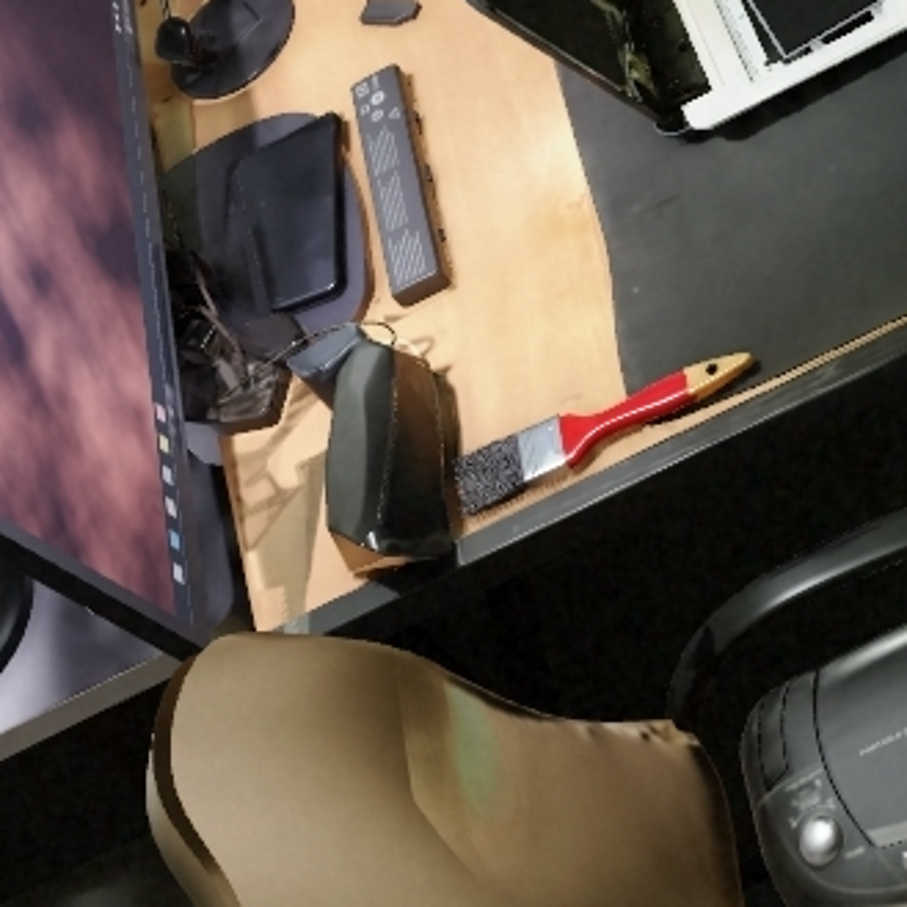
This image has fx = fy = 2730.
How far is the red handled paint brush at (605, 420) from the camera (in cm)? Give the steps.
Actual size ≈ 19.6 cm
Opposite edges: (457, 490), (749, 353)
Size in pixels = √((749 - 457)² + (490 - 353)²) = 323 px
Distance = focal length · actual size / size in pixels = 2730 · 19.6 / 323 = 165.7 cm
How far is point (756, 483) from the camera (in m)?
2.443
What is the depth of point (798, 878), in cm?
153.2
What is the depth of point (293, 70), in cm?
196.0
